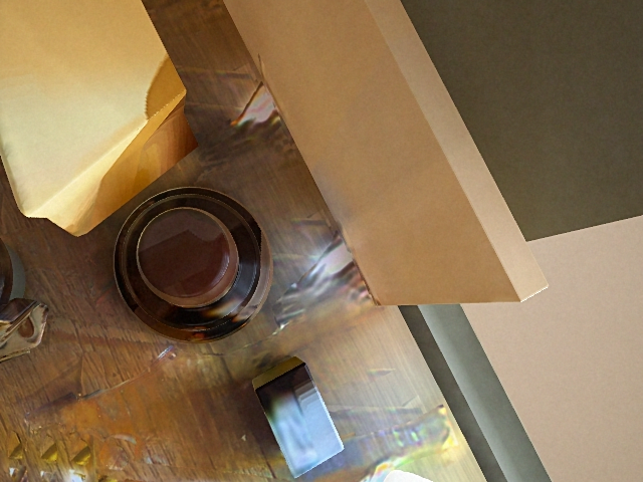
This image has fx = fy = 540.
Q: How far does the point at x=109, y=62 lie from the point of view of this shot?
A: 36.5 centimetres
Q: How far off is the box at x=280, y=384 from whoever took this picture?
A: 42.9 centimetres
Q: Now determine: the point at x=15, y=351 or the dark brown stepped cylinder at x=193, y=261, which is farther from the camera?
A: the point at x=15, y=351
